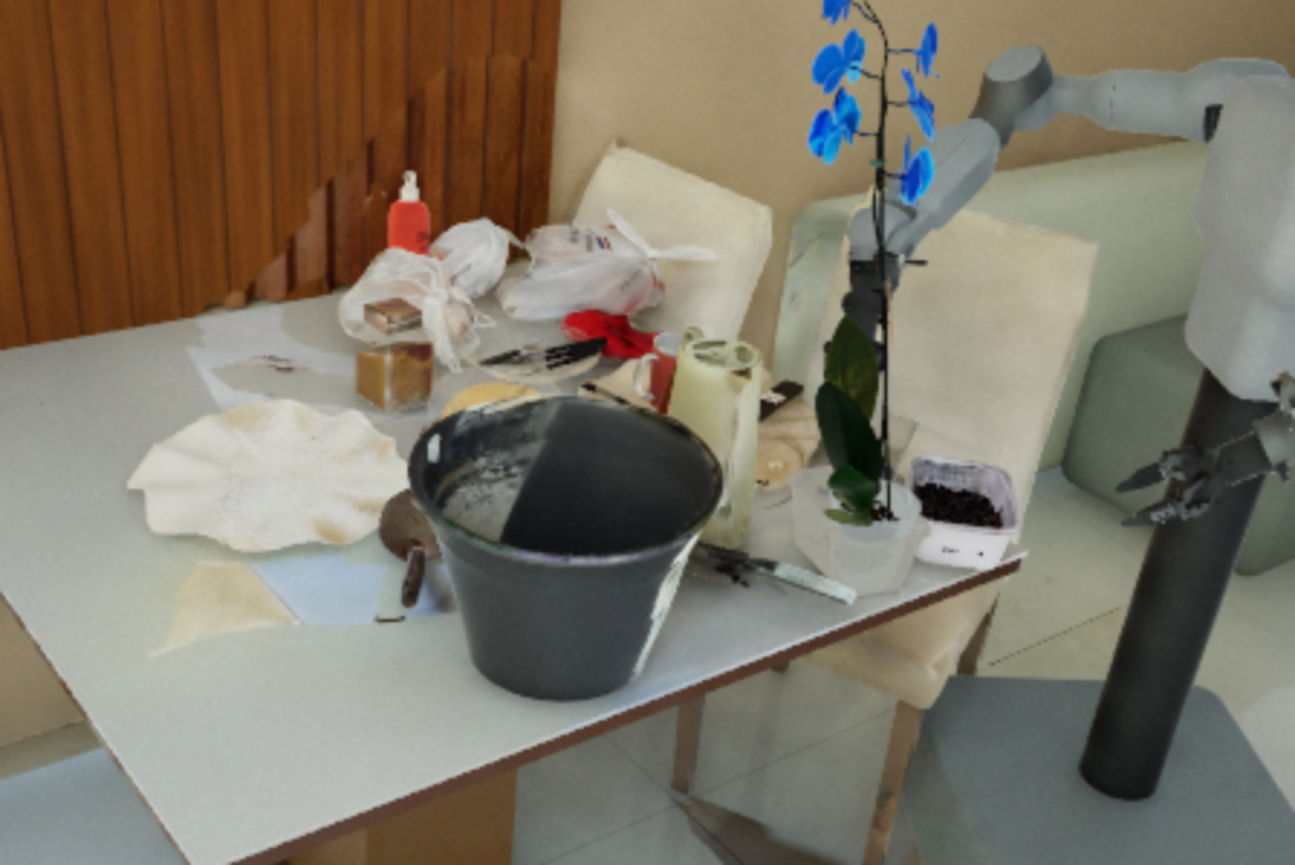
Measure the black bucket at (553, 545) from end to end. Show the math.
Real span: about 35.6 cm
Opposite edges: (537, 396), (635, 676)
Apparent span = sqrt((635 - 537)^2 + (676 - 396)^2) = 297 px
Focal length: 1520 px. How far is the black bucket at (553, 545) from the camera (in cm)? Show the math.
Depth = focal length * real span / apparent span = 1520 * 35.6 / 297 = 182.2 cm
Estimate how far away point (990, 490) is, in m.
2.128
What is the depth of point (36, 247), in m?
2.219
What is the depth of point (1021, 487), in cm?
267.8
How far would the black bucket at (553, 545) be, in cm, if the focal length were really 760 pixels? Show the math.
Depth = focal length * real span / apparent span = 760 * 35.6 / 297 = 91.1 cm
